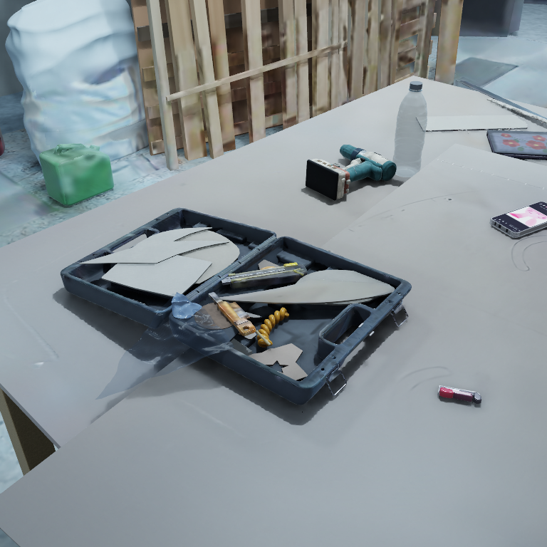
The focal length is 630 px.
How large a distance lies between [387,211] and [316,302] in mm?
423

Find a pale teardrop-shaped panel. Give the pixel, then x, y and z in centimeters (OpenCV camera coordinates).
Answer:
[315,288], at (7.4, 2.6, 110.3)

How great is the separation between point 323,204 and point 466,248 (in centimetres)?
36.7

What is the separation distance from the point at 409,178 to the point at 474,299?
55.2cm

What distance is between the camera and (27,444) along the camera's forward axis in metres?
1.43

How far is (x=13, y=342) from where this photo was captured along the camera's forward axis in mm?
1086

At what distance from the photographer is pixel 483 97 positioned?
2102 millimetres

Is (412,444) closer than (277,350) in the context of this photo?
Yes

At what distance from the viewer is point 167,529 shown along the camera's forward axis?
2.486 feet

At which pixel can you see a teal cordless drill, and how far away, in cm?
(323, 179), 150.3 cm

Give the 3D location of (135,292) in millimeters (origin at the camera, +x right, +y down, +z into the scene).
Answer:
(-255, 35, 1169)

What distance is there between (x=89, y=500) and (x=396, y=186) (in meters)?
1.07

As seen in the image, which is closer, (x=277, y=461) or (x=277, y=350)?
(x=277, y=461)

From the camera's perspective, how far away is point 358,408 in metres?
0.92

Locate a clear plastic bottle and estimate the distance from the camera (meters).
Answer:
(414, 108), 1.500 meters

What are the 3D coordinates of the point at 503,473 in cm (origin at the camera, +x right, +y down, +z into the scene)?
(30.0, 26.0, 82.2)

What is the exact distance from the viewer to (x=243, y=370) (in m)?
0.95

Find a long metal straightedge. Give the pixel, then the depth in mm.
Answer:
(488, 93), 2124 mm

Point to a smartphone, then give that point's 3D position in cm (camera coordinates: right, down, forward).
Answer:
[535,212], at (56.8, -13.2, 136.5)

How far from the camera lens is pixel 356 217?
1439 mm

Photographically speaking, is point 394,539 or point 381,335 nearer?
point 394,539

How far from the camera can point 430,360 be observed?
1000 millimetres

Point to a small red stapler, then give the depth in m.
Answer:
(454, 394), 0.925 m
